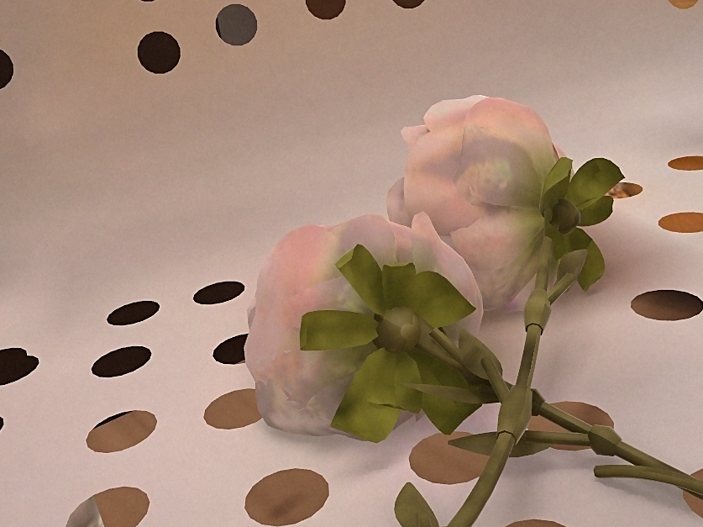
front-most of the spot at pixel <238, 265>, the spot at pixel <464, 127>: The spot at pixel <464, 127>
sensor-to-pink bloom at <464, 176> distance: 24.8 centimeters
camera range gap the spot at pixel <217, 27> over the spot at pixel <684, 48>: 61.8 centimeters
